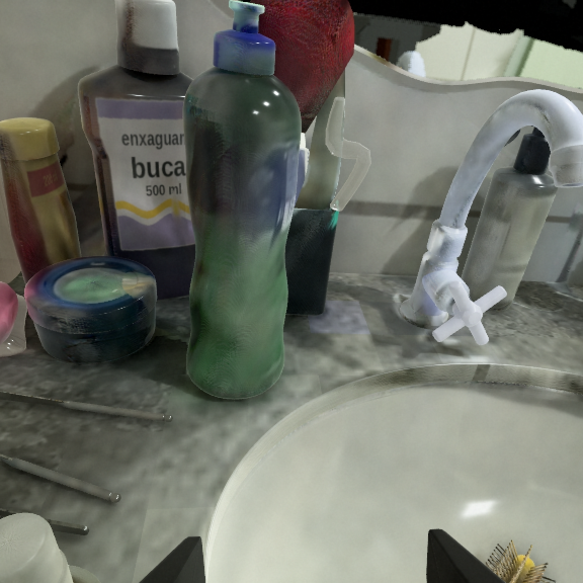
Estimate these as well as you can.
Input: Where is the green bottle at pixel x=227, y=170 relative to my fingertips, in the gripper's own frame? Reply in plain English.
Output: Measured from the fingertips in the tool frame, the green bottle at pixel x=227, y=170 lies 0.038 m left, 0.082 m up and 0.140 m forward.
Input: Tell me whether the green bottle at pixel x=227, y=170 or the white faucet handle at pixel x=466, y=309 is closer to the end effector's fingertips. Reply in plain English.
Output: The hand is nearer to either the green bottle at pixel x=227, y=170 or the white faucet handle at pixel x=466, y=309, and that one is the green bottle.
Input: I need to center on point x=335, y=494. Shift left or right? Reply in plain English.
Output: In the photo, point x=335, y=494 is found to the right of the gripper.
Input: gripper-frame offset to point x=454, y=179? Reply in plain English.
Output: The TCP reaches point x=454, y=179 after a tool-frame translation of 0.105 m right, 0.077 m up and 0.253 m forward.
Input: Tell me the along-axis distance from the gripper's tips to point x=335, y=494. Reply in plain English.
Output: Looking down the gripper's axis, the fingertips are behind point x=335, y=494 by 0.207 m.
